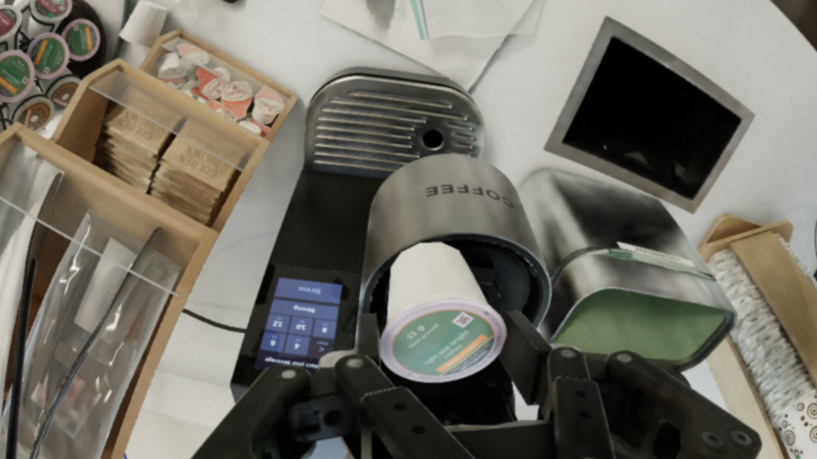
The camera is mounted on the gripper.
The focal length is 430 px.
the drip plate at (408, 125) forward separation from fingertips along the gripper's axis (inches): 12
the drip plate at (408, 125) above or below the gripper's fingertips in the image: above
